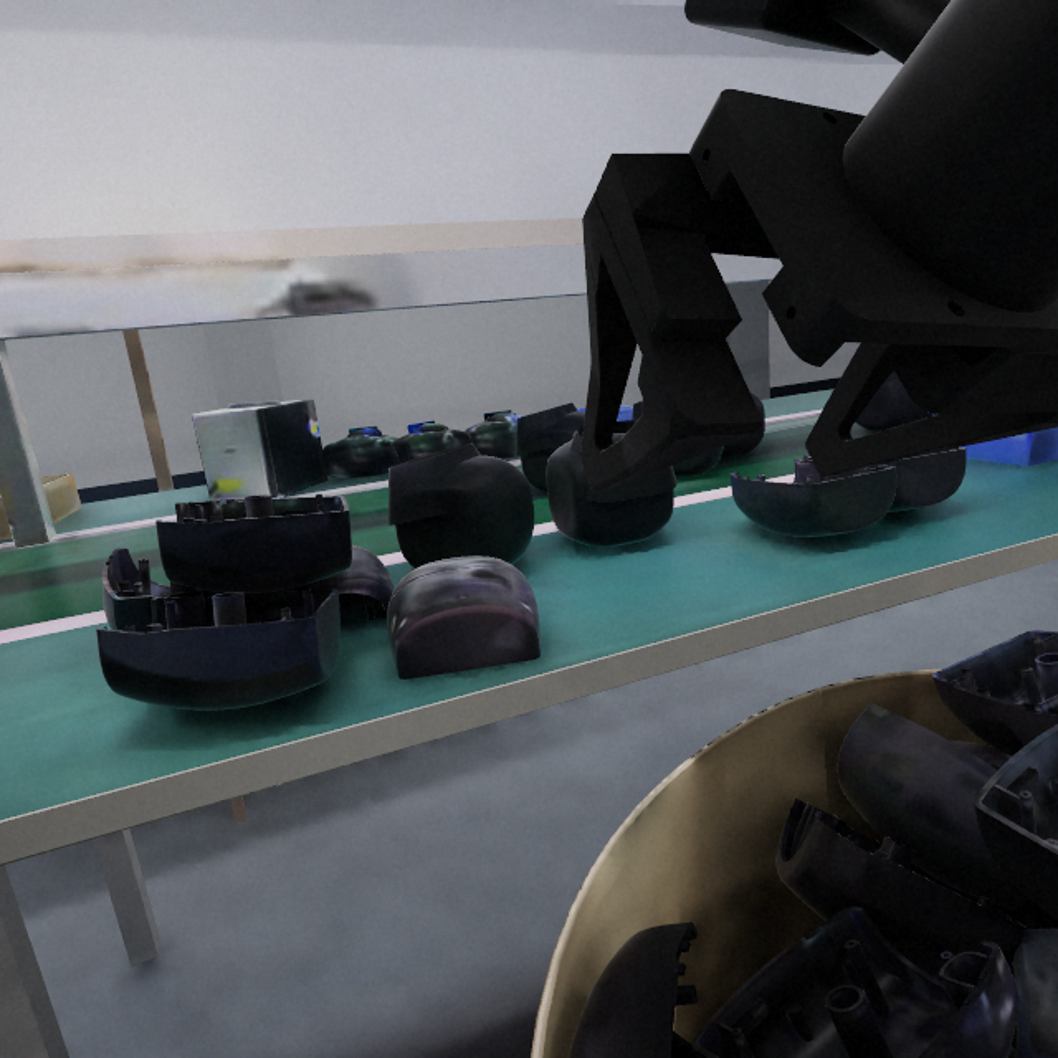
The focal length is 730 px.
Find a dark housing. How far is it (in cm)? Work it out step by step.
Location: (475, 617)
Opposite edges: (387, 625), (537, 602)
Apparent size = sqrt((537 - 387)**2 + (625 - 602)**2) = 152 px
True size ~ 10.1 cm
Distance from the camera = focal length * true size / apparent size = 730 * 10.1 / 152 = 48.5 cm
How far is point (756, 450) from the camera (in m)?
1.127
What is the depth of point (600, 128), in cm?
115.0
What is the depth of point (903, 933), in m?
0.414
